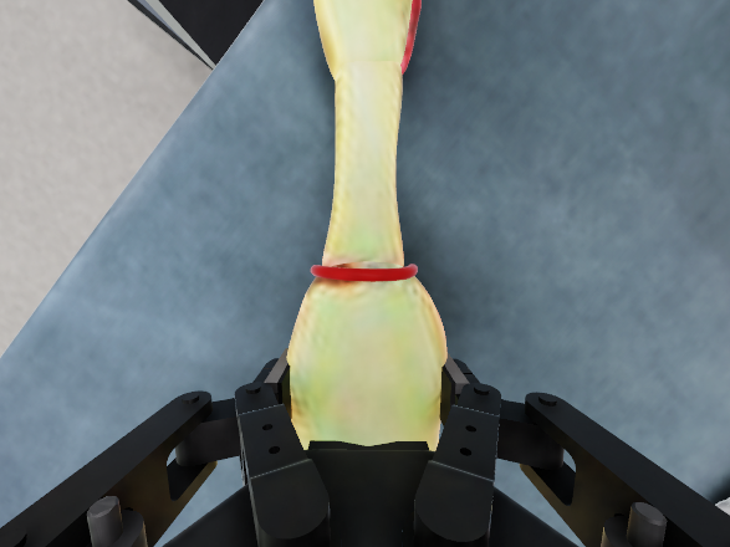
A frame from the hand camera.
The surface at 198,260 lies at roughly 17.3 cm from the camera.
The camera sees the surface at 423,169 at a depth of 16.9 cm.
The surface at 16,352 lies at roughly 17.9 cm from the camera.
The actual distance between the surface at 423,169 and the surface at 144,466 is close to 16.4 cm.
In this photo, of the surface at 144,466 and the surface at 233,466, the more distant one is the surface at 233,466.
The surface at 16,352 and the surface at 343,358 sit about 21.4 cm from each other.
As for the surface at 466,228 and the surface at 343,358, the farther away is the surface at 466,228.
